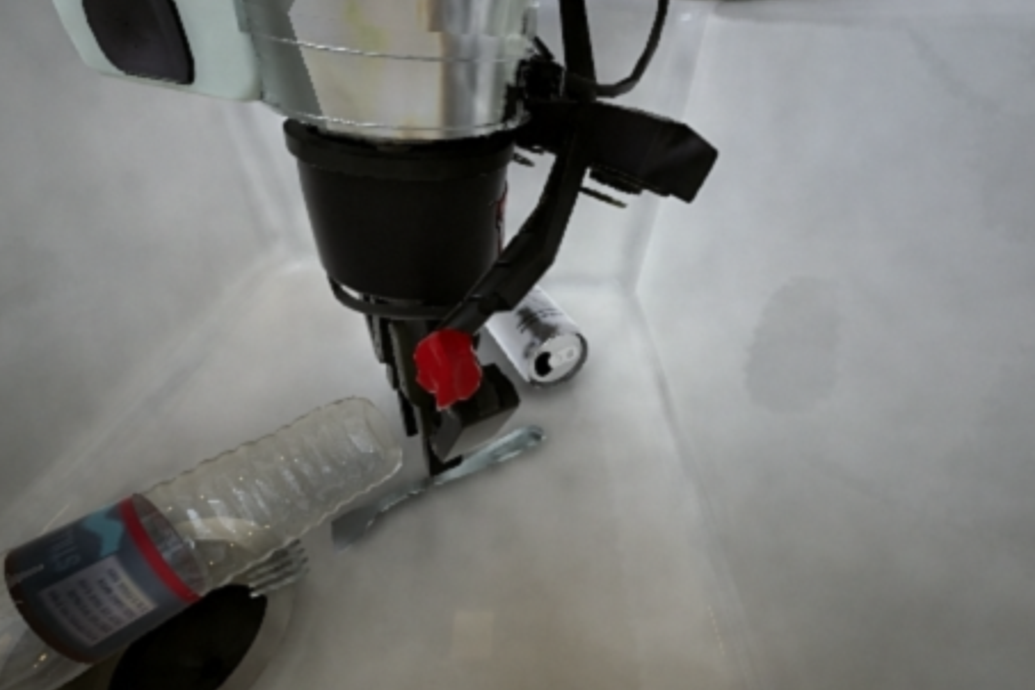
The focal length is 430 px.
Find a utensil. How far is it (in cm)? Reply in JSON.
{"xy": [515, 442], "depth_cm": 29.2}
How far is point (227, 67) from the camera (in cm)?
11.1
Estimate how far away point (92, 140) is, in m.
0.256
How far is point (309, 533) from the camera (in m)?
0.240
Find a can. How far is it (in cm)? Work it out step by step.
Pixel: (535, 332)
Edges: (512, 361), (570, 318)
Size in pixels = √((570 − 512)² + (361 − 318)²) = 72 px
True size ≈ 5.4 cm
Distance from the camera = focal length × true size / size in pixels = 430 × 5.4 / 72 = 32.2 cm
